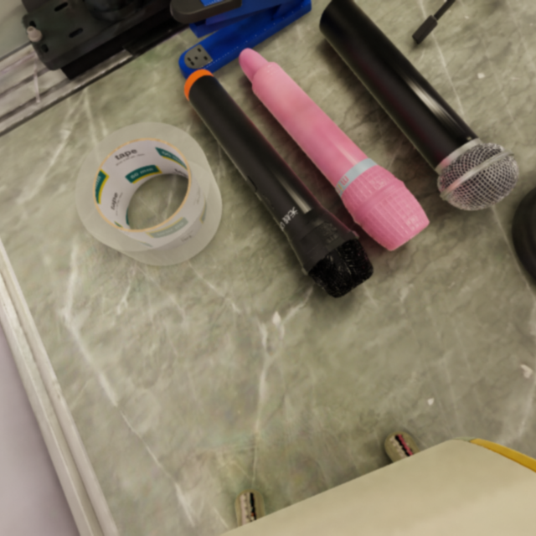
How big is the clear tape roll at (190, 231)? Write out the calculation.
True span ≈ 12.0 cm
Opposite edges: (85, 158), (218, 224)
Span in pixels = √((218 − 85)² + (224 − 158)²) = 148 px
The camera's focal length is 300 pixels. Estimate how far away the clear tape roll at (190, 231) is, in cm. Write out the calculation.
Depth = focal length × true span / span in pixels = 300 × 12.0 / 148 = 24.3 cm
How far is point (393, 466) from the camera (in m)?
0.15
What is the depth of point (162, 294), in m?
0.27
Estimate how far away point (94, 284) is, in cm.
27.9
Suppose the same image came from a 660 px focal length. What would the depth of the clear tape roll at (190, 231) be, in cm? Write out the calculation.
Depth = focal length × true span / span in pixels = 660 × 12.0 / 148 = 53.5 cm
